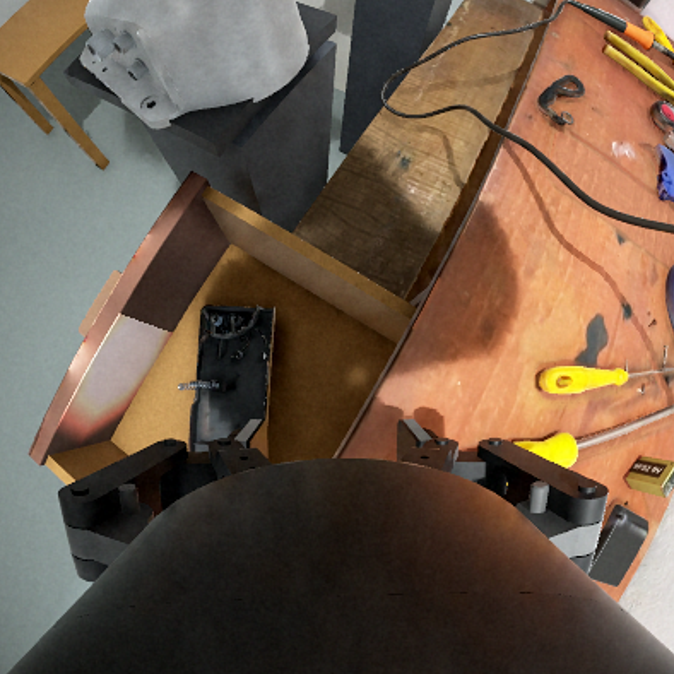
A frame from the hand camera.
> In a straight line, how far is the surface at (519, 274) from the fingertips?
18.2 cm
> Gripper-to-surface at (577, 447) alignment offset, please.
16.4 cm right / 3.2 cm down
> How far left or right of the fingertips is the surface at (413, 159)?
9.9 cm right
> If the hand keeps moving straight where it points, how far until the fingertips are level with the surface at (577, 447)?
4.4 cm
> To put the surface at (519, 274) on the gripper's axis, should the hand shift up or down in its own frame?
up
